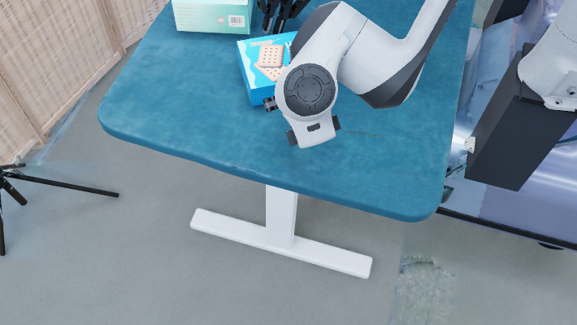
**Guess how far pixel (505, 6) is from the lens.
A. 2.46 m
B. 1.49 m**
B

**Is it the case that pixel (149, 54) lies farther from the camera than pixel (77, 26)?
A. No
B. Yes**
A

**Please give distance of pixel (526, 94) from pixel (505, 6).
A. 1.60 m
B. 0.92 m
C. 0.31 m
D. 0.53 m**
D

